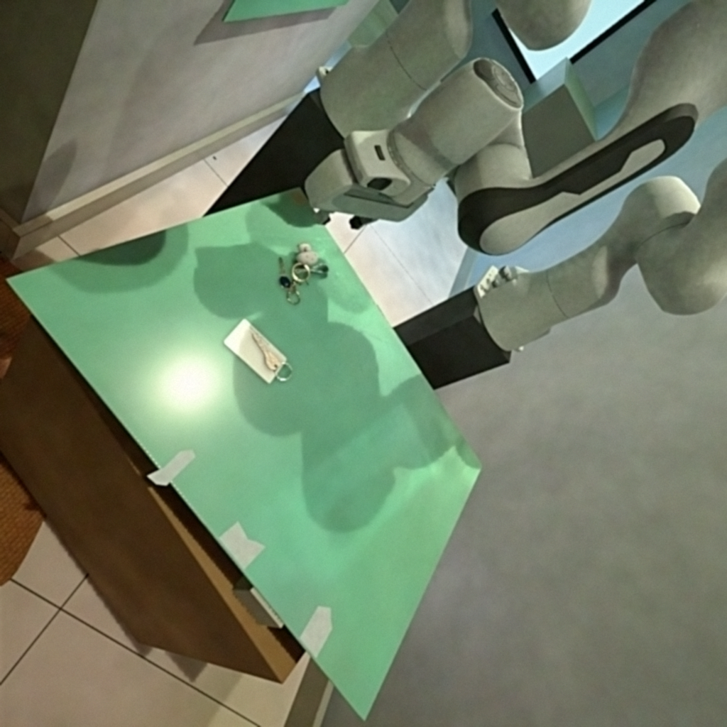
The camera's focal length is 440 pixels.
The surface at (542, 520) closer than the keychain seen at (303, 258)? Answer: nope
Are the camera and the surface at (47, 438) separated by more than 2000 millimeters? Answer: nope
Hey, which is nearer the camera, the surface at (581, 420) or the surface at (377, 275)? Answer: the surface at (581, 420)
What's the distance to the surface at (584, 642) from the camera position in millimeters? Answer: approximately 794 millimeters
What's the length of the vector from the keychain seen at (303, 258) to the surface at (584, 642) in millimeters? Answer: approximately 845 millimeters
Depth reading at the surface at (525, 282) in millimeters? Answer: approximately 869 millimeters
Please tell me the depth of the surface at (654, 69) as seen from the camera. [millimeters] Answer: approximately 443 millimeters
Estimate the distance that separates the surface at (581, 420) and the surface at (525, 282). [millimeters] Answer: approximately 515 millimeters
